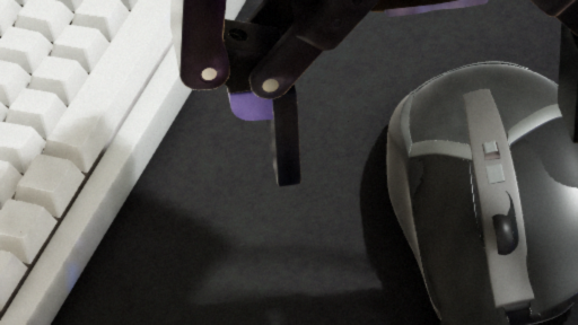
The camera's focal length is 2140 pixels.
- Checking: how far is the spot at pixel x=386, y=3 from my camera right now, in centimetres? Round it. Answer in JSON.
- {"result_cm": 61}
- Please tell me the depth of the spot at pixel x=142, y=279 as seen from the camera. Report lengths in centimetres. Round it. Answer in JSON.
- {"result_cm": 74}
- Distance from the spot at pixel x=139, y=15 to the spot at pixel x=386, y=3, in centimetres? Round it. Answer in JSON.
- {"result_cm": 21}
- how far apart the spot at pixel x=234, y=23 and the spot at pixel x=142, y=279
Report lengths in centimetres. Round it. Answer in JSON.
- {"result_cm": 15}
- What's the depth of the spot at pixel x=196, y=18 in this frame, in centimetres? Round it. Answer in JSON.
- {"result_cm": 60}
